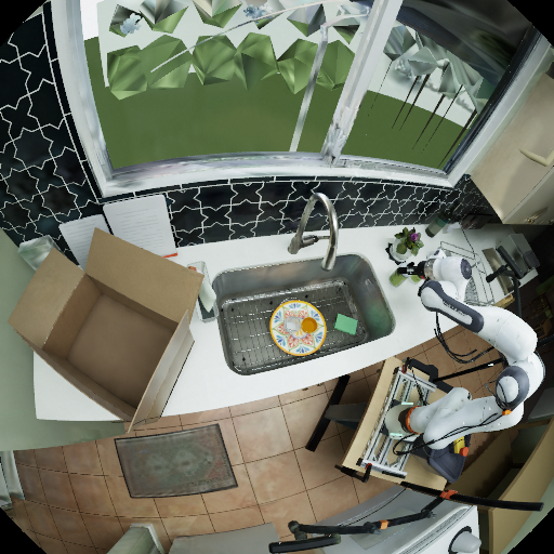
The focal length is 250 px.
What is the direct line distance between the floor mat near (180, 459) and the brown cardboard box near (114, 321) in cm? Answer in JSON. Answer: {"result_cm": 113.5}
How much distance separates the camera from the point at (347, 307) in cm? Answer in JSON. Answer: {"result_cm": 124.4}
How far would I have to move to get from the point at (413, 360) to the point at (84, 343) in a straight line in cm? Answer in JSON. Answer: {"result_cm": 149.6}
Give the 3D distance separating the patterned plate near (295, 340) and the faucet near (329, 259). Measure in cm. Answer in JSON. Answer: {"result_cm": 49.8}
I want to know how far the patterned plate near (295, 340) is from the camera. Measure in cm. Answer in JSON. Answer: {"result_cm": 108.3}
